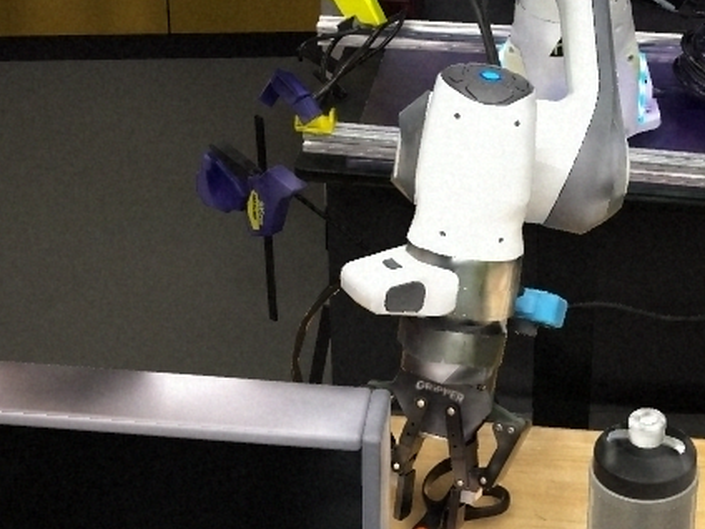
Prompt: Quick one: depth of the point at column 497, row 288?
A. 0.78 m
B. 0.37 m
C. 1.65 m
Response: C. 1.65 m

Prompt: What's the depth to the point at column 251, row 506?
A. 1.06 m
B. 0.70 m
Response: B. 0.70 m

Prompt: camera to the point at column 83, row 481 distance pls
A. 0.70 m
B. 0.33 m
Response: A. 0.70 m

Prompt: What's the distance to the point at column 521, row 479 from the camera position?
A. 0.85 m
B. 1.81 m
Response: B. 1.81 m

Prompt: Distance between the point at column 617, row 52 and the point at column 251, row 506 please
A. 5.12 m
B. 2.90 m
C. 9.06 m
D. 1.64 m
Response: D. 1.64 m

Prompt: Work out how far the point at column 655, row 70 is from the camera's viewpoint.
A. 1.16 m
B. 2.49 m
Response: B. 2.49 m

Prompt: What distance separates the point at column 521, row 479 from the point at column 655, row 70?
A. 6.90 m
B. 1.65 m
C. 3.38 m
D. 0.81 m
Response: D. 0.81 m

